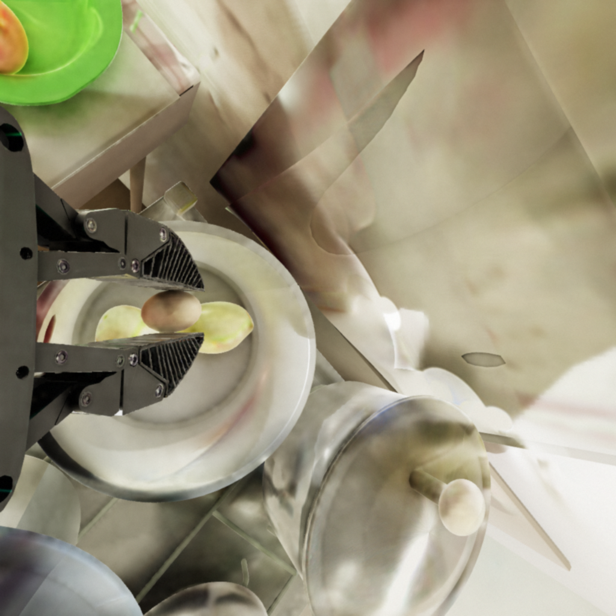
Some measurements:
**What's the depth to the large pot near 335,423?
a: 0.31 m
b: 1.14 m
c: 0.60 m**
a: 0.31 m

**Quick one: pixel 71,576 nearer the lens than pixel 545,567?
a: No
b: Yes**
b: Yes

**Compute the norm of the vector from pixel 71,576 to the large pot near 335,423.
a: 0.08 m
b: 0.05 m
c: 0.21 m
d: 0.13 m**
c: 0.21 m

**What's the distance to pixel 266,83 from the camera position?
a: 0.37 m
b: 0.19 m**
a: 0.37 m

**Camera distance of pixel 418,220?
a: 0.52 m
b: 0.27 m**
b: 0.27 m

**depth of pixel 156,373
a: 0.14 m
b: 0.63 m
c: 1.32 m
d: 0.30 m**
a: 0.14 m

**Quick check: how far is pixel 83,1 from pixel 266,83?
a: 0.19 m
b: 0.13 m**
a: 0.19 m

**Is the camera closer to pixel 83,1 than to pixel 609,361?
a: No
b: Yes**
a: No

